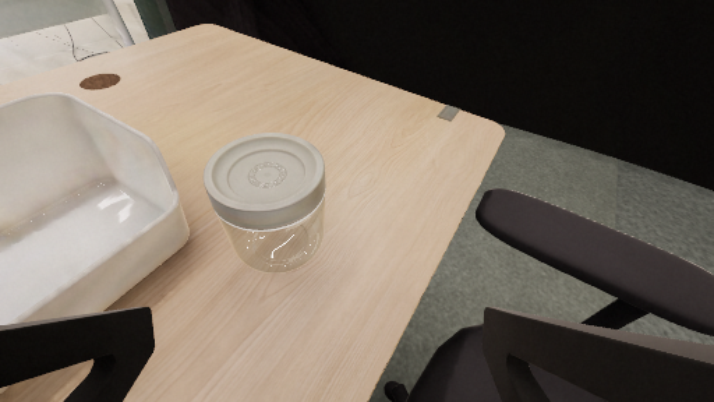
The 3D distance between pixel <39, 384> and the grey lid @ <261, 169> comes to one hundred eighty-seven millimetres.
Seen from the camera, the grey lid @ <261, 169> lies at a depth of two hundred fourteen millimetres.
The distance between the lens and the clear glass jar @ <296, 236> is two hundred nine millimetres.
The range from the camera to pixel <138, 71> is four hundred fifty-eight millimetres.
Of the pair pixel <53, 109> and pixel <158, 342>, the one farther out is pixel <53, 109>.
